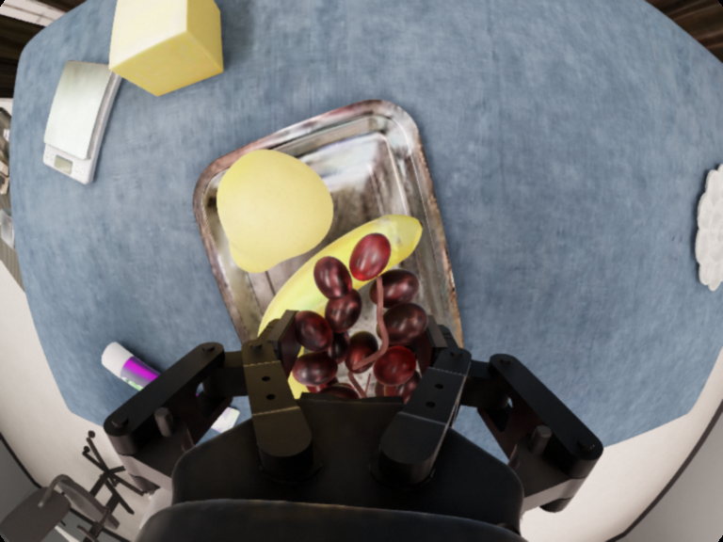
> What distance is the kitchen scale at (80, 147) from the camera at? Tell me briefly.
0.198 m or so.
> Farther one, the yellow pear at (298, 204) or the red grapes at (405, 323)? Tell me briefly.
It would be the yellow pear.
> Please tell me the depth of the spot at (299, 303) as seen from the camera. Tell me briefly.
The depth is 0.216 m.
> Range to the spot at (250, 24)? Tell me briefly.
Around 0.188 m.
> Nearer to camera: the spot at (557, 234), or the spot at (490, 377)? Tell me briefly.
That's the spot at (490, 377).
> Depth reading at the spot at (188, 274)? Tell me briefly.
Maybe 0.251 m.
> What's the range from the camera to the spot at (284, 115)? Tell me briefly.
That's 0.213 m.
> How far from the red grapes at (405, 323) is the kitchen scale at (80, 147)? Tell me briefly.
0.337 m or so.
